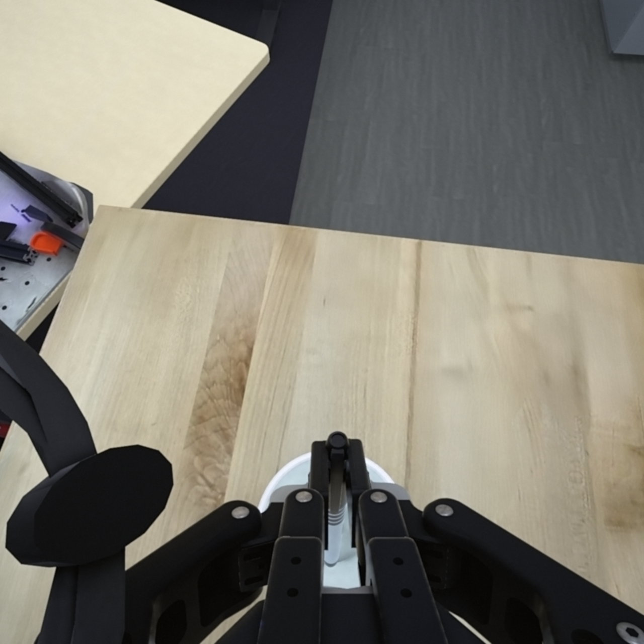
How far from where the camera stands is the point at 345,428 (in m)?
0.372

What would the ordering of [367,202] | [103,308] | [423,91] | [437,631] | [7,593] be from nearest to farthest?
1. [437,631]
2. [7,593]
3. [103,308]
4. [367,202]
5. [423,91]

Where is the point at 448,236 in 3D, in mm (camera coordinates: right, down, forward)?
(426, -290, 1485)

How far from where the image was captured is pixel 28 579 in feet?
1.089

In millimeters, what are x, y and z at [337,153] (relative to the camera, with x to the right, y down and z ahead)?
(57, -625, 1626)

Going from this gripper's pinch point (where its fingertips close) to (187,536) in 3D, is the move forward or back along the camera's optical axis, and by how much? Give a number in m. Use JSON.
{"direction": "back", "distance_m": 0.061}

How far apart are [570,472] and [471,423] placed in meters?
0.085

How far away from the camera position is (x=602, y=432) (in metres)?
0.368

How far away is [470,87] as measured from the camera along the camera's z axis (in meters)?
1.745

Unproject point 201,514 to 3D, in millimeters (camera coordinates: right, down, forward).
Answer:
(-95, 152, 348)

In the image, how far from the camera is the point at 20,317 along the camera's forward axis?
553mm

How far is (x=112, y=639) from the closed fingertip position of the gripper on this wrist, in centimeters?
13.2

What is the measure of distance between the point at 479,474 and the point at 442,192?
53.63 inches

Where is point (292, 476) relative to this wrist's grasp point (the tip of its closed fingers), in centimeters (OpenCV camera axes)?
(-2.4, 4.0, 9.6)

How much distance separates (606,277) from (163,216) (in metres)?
0.445

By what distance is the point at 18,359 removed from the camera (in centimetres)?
6.3

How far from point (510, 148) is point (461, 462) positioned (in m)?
1.588

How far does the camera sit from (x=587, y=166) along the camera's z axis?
1.590 meters

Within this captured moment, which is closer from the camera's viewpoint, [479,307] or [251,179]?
[479,307]

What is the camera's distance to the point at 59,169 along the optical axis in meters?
0.650

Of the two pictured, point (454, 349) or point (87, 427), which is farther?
point (454, 349)

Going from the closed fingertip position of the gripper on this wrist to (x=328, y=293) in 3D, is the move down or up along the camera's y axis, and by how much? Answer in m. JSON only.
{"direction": "up", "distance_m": 0.084}

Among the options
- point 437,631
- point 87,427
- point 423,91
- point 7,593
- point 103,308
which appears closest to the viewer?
point 87,427

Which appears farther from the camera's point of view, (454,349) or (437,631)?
(454,349)

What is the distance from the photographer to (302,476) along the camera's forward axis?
0.292 m

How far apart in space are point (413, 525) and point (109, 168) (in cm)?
68.5

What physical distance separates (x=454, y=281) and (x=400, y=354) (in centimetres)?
9.3
